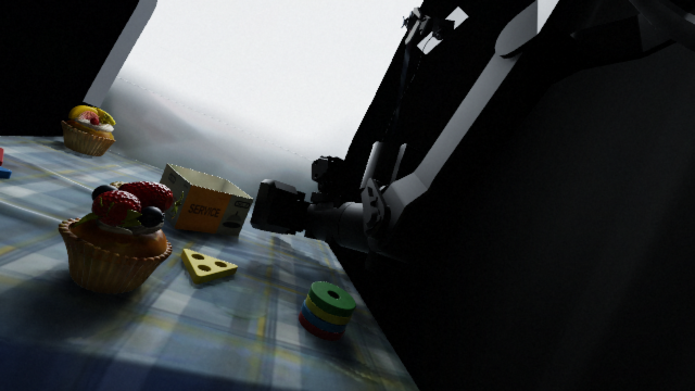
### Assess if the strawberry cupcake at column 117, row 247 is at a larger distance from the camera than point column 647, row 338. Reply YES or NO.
NO

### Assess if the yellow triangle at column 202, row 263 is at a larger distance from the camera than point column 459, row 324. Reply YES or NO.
NO

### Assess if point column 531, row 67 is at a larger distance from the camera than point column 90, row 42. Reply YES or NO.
NO

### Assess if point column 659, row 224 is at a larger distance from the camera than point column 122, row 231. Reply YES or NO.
YES

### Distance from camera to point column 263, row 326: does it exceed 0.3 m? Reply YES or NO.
NO

